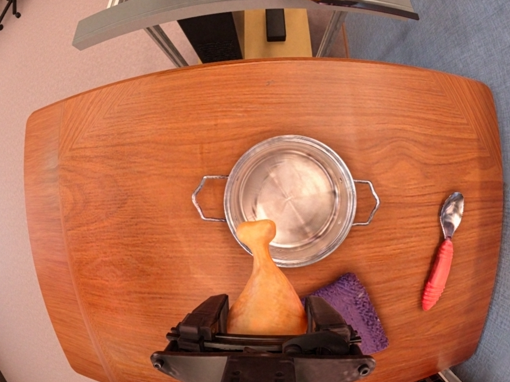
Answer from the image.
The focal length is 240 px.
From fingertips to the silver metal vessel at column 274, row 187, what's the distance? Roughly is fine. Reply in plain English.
Around 10 cm, I'd say.
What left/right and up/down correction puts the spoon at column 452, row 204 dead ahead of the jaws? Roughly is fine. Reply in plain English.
19 cm right and 6 cm up should do it.
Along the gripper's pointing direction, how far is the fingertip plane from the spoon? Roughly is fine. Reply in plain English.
Roughly 6 cm ahead of the tips.
